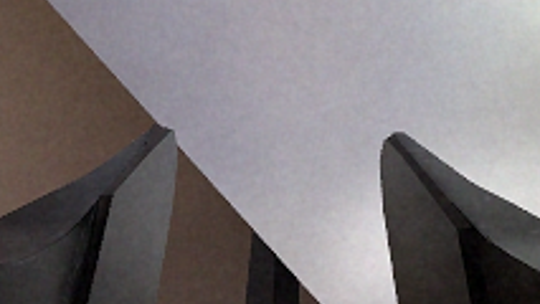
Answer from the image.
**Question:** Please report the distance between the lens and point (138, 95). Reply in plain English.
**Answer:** In this image, the depth of point (138, 95) is roughly 25.2cm.

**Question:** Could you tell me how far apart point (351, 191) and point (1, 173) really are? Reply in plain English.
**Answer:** The segment joining point (351, 191) and point (1, 173) has a length of 72.3cm.

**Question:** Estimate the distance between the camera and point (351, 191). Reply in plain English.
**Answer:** The image puts point (351, 191) at a depth of 27.2cm.

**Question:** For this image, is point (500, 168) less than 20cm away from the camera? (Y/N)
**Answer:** N

